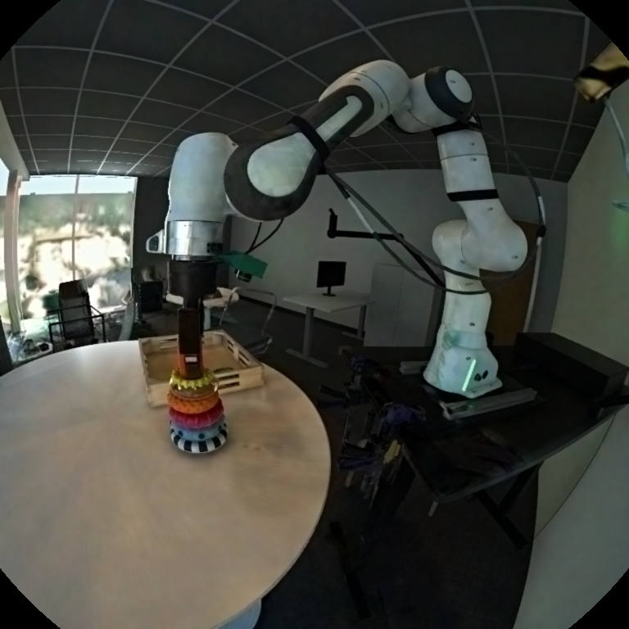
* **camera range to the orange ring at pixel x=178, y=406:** 38 centimetres
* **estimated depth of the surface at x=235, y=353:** 77 centimetres
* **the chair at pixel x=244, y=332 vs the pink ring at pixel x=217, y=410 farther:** the chair
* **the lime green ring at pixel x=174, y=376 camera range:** 39 centimetres
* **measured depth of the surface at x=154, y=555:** 20 centimetres
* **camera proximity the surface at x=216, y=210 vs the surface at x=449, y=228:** the surface at x=216, y=210
